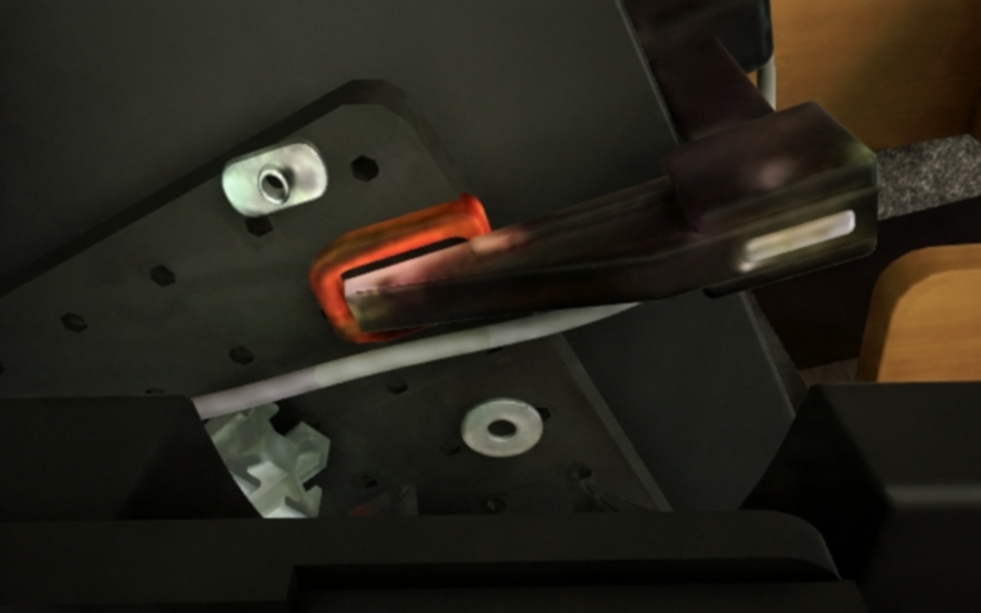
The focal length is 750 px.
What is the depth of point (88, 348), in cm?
16.7
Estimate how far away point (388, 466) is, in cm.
19.4
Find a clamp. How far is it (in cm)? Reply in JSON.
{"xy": [816, 180], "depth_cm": 11.4}
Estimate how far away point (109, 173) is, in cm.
15.5
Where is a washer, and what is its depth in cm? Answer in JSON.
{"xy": [526, 414], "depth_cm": 18.0}
